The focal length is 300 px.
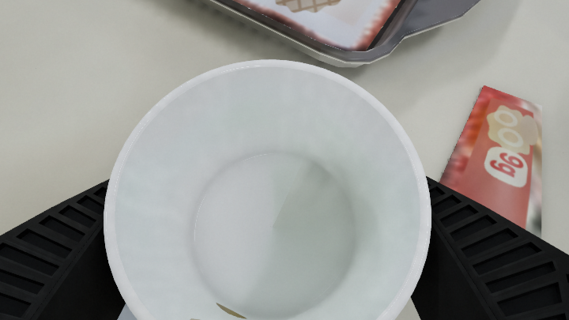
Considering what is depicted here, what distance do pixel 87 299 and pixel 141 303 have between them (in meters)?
0.013

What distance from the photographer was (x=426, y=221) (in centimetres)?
7.0

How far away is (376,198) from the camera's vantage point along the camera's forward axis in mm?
101

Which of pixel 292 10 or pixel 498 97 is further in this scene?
pixel 292 10

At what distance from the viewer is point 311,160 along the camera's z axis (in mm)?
133

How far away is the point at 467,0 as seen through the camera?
0.551ft

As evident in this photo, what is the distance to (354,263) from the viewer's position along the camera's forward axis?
11.2 centimetres

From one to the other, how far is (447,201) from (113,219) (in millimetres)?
86

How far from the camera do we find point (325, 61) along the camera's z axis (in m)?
0.173

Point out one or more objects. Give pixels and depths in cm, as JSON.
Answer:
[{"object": "white brown patterned mug", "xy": [284, 163], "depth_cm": 13.3}, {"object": "dark gray serving tray", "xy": [420, 13], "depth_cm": 16.4}]

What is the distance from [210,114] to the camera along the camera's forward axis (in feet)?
0.326

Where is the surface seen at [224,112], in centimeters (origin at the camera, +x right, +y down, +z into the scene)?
(-2.1, -1.6, 10.2)

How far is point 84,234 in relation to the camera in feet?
0.225

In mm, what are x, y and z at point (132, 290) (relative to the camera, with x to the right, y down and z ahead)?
(-33, 28, 63)

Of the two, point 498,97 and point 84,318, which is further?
point 498,97

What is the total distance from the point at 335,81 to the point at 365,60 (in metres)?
0.078

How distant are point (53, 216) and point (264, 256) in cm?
7.3

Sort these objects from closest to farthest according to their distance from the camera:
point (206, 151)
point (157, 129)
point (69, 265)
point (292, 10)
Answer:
point (69, 265), point (157, 129), point (206, 151), point (292, 10)
